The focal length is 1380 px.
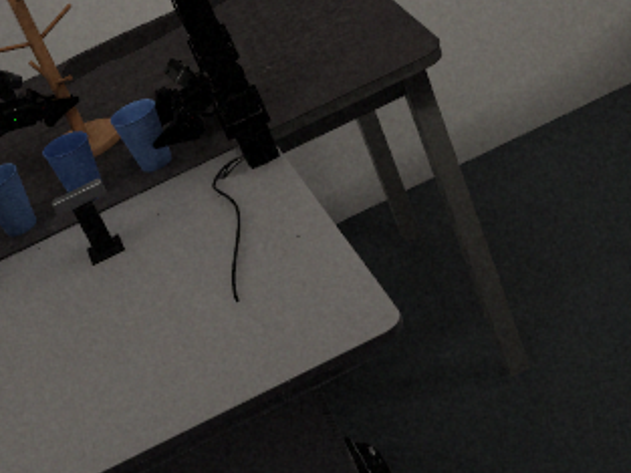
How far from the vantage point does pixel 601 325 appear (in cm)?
292.6

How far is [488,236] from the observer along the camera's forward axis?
3.352m

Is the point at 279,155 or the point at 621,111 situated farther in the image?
the point at 621,111

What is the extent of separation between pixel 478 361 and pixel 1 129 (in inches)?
44.22

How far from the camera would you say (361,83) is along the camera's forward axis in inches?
97.46

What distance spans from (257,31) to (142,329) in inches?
38.84

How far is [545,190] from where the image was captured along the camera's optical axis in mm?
3434

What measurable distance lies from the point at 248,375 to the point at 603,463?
0.987 m

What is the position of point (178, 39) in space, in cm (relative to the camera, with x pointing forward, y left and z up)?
(298.0, 29.6, 42.6)

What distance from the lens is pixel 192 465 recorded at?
6.328ft

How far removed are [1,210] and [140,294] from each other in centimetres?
41.7

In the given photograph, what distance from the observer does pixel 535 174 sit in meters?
3.512

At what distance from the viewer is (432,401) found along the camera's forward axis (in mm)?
2912

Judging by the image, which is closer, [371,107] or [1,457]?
[1,457]

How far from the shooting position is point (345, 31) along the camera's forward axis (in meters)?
2.694

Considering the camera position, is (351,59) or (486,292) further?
(486,292)

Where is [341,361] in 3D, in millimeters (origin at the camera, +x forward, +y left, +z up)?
(1836, -35, -166)
